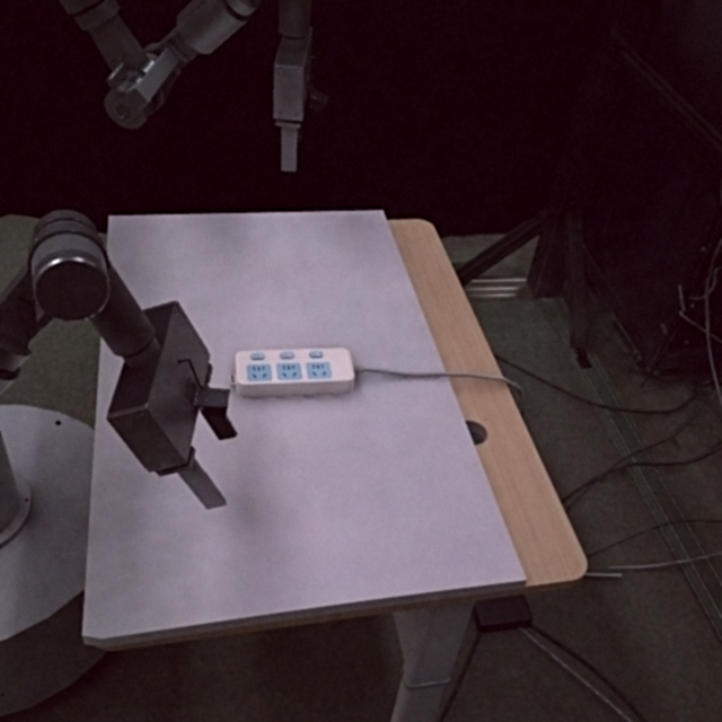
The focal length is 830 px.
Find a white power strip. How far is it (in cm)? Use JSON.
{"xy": [333, 366], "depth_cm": 116.3}
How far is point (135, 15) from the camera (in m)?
2.026
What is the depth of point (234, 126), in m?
2.255
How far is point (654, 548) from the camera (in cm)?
180.5
